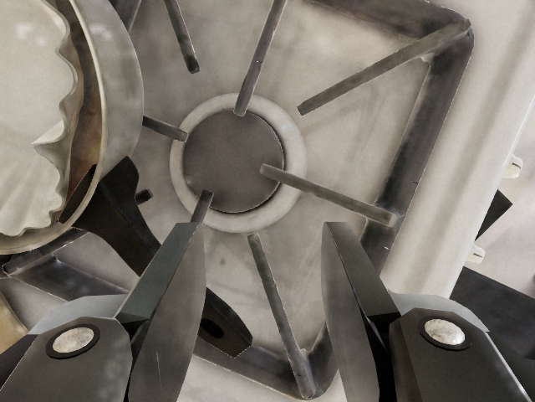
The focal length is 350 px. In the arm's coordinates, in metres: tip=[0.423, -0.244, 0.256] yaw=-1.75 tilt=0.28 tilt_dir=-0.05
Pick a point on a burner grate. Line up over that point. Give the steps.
Burner grate: pixel (445, 45)
Where the gripper would land: (273, 208)
Gap right in the picture ≈ 0.102 m
Gap up in the picture ≈ 0.100 m
Picture right, in the arm's axes = (cos(yaw), sin(yaw)) = (cos(-1.75), sin(-1.75)) = (-0.178, -0.984)
Picture up, in the arm's axes = (-sin(yaw), cos(yaw)) = (0.984, -0.178)
Move = gap right × picture right + gap up × picture up = 0.102 × (-0.178, -0.984) + 0.100 × (0.984, -0.178) = (0.080, -0.118) m
New position = tip + move = (0.423, -0.244) + (0.080, -0.118) = (0.503, -0.362) m
Length of the move = √(0.080² + (-0.118)²) = 0.143 m
Lined up to begin with (within 0.02 m)? 0.143 ≥ 0.02, so no
